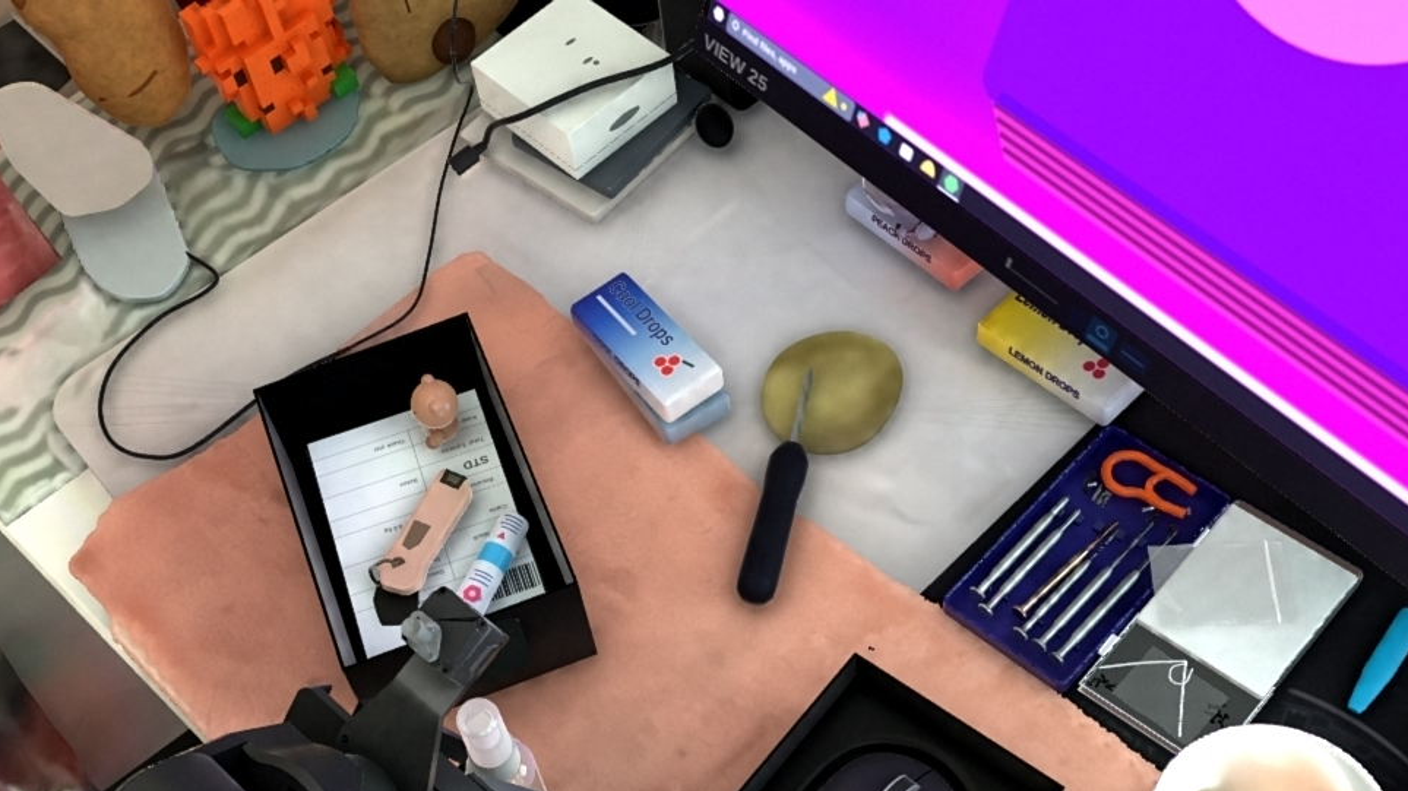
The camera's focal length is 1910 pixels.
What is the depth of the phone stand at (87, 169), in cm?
103.0
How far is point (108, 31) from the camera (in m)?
1.079
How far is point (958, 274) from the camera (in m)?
1.007
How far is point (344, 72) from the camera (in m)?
1.151
